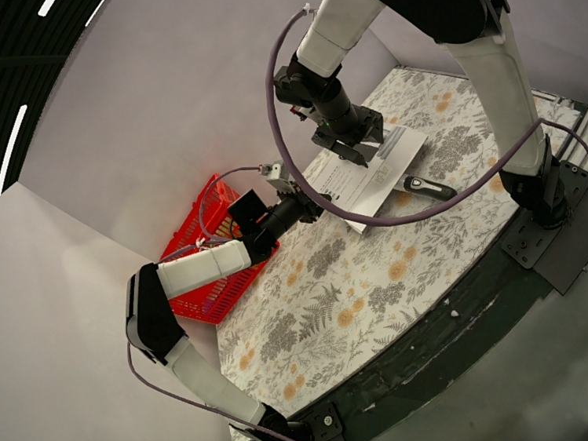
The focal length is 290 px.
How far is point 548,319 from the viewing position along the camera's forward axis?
287mm

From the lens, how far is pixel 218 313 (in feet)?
3.080

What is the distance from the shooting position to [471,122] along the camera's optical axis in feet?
1.825

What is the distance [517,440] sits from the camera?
0.753ft

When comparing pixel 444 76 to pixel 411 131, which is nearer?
pixel 411 131

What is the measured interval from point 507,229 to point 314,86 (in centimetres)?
39.1

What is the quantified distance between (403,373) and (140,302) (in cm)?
42.3

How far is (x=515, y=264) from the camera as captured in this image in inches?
14.31

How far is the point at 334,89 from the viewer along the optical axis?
1.385 ft

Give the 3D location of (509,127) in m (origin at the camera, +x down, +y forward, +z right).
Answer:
(-0.098, 0.240, 0.224)

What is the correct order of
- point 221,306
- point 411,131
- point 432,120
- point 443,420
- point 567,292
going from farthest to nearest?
1. point 221,306
2. point 432,120
3. point 411,131
4. point 443,420
5. point 567,292

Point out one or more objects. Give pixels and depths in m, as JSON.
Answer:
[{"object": "red plastic basket", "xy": [202, 293], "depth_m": 0.874}, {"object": "black hair clipper", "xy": [415, 188], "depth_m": 0.559}]

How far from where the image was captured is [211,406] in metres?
0.389

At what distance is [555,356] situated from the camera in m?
0.253

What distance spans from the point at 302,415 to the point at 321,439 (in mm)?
92

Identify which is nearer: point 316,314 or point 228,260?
point 228,260

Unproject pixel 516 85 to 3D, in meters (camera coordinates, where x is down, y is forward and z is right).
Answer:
(-0.122, 0.191, 0.198)

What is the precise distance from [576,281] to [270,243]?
1.750ft
